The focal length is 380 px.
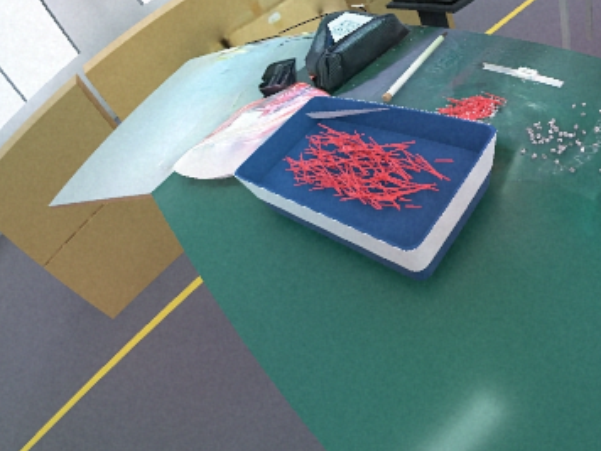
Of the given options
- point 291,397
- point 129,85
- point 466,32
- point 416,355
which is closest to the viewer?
point 416,355

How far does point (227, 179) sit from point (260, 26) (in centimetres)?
124.8

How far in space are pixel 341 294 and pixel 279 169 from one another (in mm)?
198

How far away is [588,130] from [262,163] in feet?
1.398

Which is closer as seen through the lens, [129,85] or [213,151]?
[213,151]

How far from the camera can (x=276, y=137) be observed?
0.502 metres

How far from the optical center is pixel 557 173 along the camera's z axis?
35.0 centimetres

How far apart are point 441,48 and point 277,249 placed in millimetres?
481

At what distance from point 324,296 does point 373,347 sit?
82 millimetres

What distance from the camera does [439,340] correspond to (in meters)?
0.305

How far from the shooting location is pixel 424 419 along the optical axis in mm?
267

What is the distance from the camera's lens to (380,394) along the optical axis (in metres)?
0.298

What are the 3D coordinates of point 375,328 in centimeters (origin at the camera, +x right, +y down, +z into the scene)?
(7.0, 9.6, 34.1)

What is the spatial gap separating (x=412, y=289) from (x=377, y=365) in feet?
0.267

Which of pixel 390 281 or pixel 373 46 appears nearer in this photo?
pixel 390 281

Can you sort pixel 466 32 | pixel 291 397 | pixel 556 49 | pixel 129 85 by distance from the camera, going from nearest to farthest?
pixel 291 397
pixel 556 49
pixel 466 32
pixel 129 85

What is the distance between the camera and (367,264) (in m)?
0.392

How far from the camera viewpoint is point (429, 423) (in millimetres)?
263

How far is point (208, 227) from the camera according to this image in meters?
0.555

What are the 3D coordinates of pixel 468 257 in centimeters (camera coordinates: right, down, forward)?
(16.3, 3.1, 34.2)

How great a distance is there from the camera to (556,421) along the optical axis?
21.5 cm

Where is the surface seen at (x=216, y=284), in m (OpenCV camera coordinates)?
(-0.106, 0.075, 0.470)

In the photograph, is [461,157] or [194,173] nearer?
[461,157]
